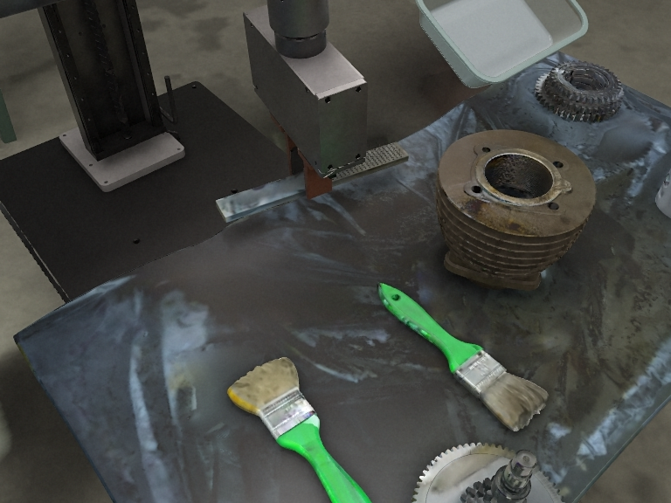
Relative to the brown metal cylinder at (526,195), the metal gear at (614,84) is further back by 20 cm.
The offset in depth of the spot at (651,484) relative to the green paintbrush at (258,397) is 69 cm.
The depth of the spot at (607,442) is 49 cm.
The camera is separated from the spot at (487,150) by 56 cm.
A string stretched from the green paintbrush at (258,397) to the metal gear at (614,84) would measure 59 cm.
From where the picture was taken, the spot at (384,475) is about 47 cm away.
The distance between the lens and the spot at (169,258) is 61 cm.
